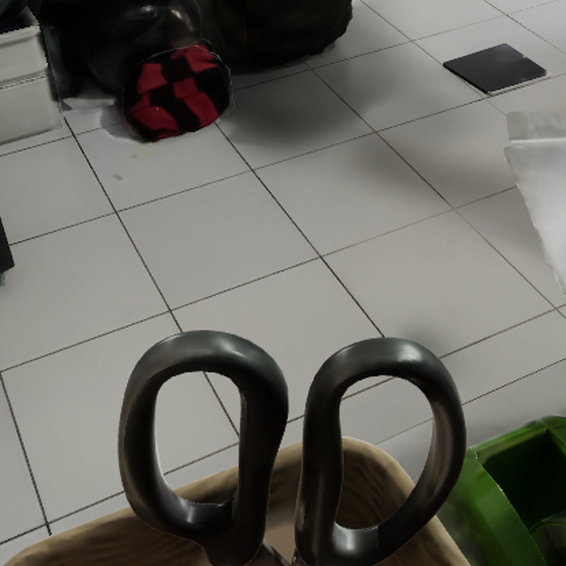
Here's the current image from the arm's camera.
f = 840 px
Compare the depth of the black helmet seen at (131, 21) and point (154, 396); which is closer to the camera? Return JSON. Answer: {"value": "point (154, 396)"}
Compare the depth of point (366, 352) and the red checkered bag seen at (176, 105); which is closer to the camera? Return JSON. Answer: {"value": "point (366, 352)"}
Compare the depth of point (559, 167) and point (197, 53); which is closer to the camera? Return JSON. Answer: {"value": "point (559, 167)"}
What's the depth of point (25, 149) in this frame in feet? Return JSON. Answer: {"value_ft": 6.0}
